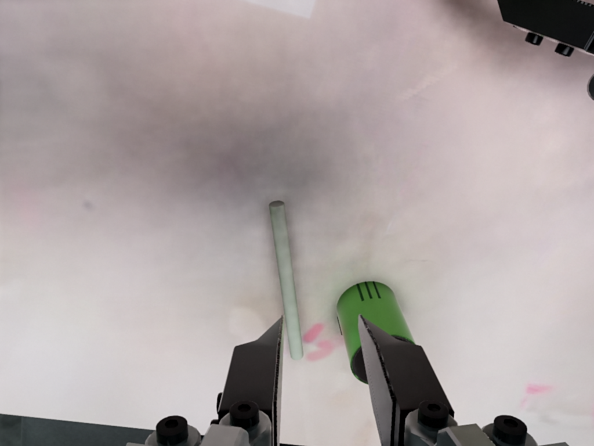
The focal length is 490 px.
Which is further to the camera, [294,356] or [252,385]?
[294,356]

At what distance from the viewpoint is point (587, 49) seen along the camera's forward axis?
0.147 meters

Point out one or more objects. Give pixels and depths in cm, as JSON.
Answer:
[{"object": "pale grey-green stick", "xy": [284, 243], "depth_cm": 25.2}]

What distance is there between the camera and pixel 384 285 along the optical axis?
0.278m

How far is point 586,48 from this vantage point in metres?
0.144

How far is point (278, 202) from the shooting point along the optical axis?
9.63 inches

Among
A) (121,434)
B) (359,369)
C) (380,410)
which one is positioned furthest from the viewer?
(121,434)

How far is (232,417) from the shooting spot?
3.54 inches

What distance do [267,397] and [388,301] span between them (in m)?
0.171

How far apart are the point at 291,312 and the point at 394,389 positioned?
0.171 m

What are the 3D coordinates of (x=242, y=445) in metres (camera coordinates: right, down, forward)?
(-0.009, 0.037, 0.081)

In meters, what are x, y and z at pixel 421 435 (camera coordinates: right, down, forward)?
(0.023, 0.039, 0.089)

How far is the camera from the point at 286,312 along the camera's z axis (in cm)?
27.5

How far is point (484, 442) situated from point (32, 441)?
0.695 m

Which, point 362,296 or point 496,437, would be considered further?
point 362,296

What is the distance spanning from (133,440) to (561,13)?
2.178 ft

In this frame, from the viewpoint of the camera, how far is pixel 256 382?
108 millimetres

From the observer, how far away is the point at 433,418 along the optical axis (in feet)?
0.293
